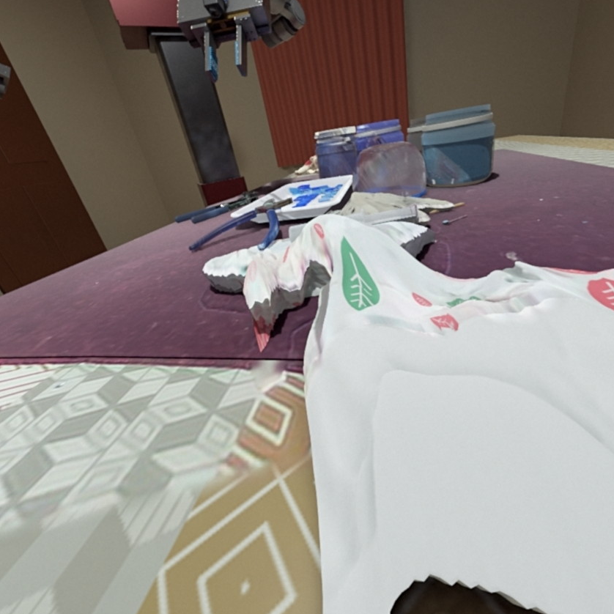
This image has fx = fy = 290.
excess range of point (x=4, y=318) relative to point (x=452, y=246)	6.5 centimetres.
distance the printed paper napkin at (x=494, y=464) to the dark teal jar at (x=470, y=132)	44.2 centimetres.
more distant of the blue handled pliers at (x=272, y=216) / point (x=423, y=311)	The blue handled pliers at (x=272, y=216).
